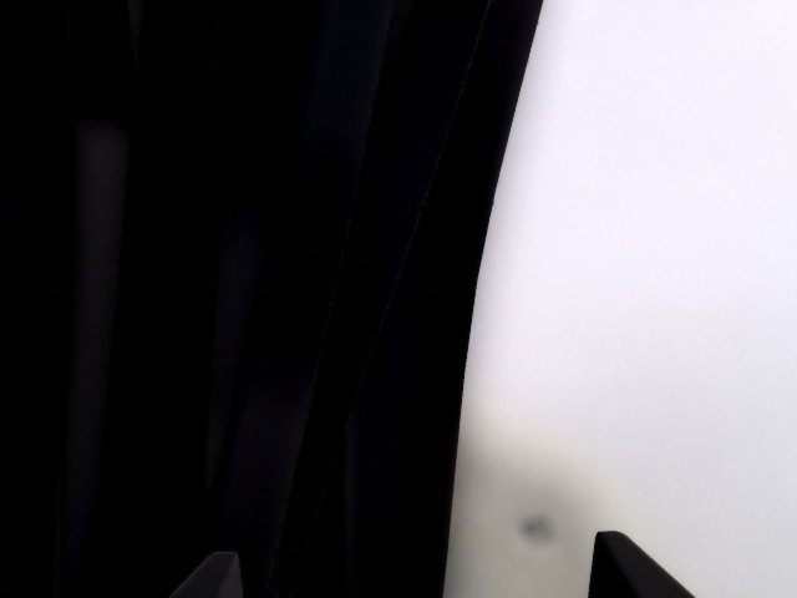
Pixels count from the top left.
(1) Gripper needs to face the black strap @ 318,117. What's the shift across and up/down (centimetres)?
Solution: 2.1 cm to the left, 2.0 cm up
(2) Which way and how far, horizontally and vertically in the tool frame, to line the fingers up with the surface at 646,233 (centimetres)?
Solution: 5.9 cm to the right, 1.1 cm down
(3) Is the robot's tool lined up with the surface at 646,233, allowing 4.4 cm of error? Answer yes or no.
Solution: No
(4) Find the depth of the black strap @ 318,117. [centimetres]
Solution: Around 21.1 cm
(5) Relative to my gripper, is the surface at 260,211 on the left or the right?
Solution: Left
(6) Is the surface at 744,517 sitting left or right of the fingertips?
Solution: Right
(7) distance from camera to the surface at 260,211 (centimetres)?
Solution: Around 21.3 cm
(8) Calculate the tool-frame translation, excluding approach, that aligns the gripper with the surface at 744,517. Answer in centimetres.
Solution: 8.3 cm to the right, 7.3 cm down
